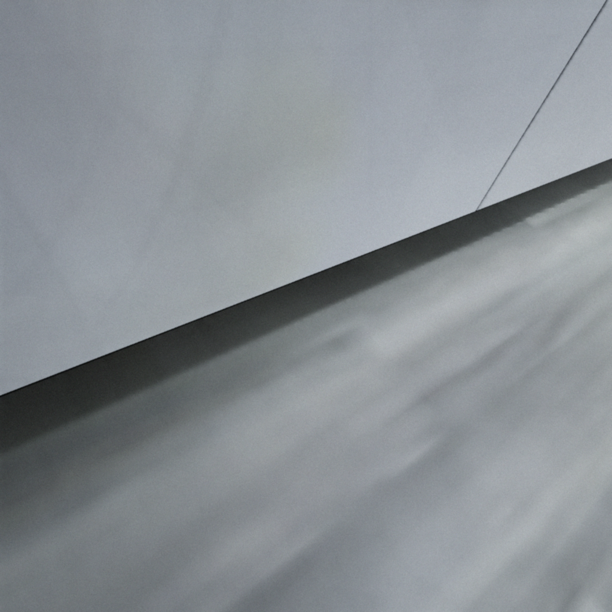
Distance of the spot at pixel 415,560 from the lens?
Looks like 24.0 centimeters.

Distance of the spot at pixel 450,555 from the lens?
Looks like 24.5 centimeters.

Distance of the spot at pixel 325,260 from the lens?
Looks like 23.2 centimeters.

Distance of the spot at pixel 361,427 from the lens?
Looks like 29.2 centimeters.

Distance of the spot at pixel 445,106 from the lens?
Looks like 18.9 centimeters.

Distance of the spot at pixel 228,608 from the lens?
Looks like 21.1 centimeters.

The spot at pixel 161,516 — depth?
23.5 centimeters or so.

